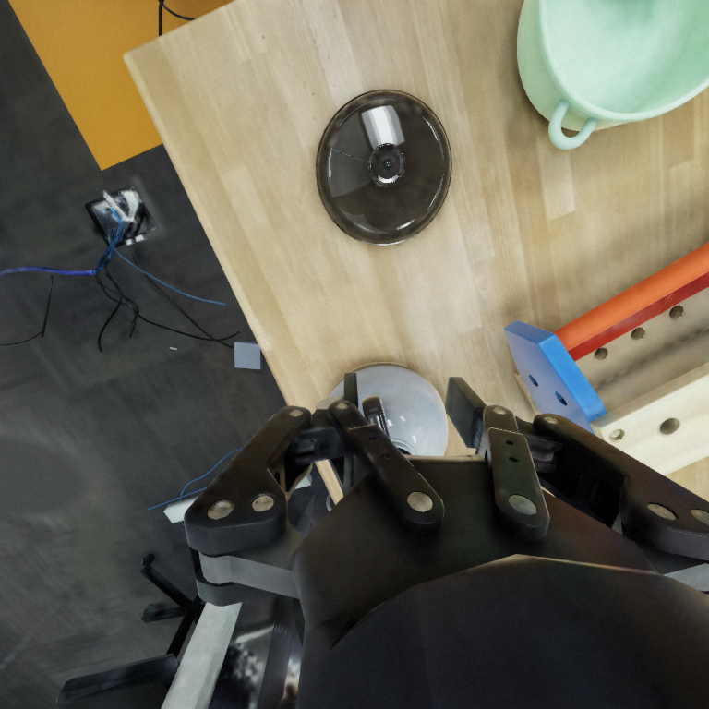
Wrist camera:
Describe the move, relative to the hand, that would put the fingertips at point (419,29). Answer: 1.1 inches to the right, then 9.8 inches up, then 6.1 inches forward
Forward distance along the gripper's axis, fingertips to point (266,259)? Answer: approximately 6.0 inches
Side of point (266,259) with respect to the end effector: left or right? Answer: left
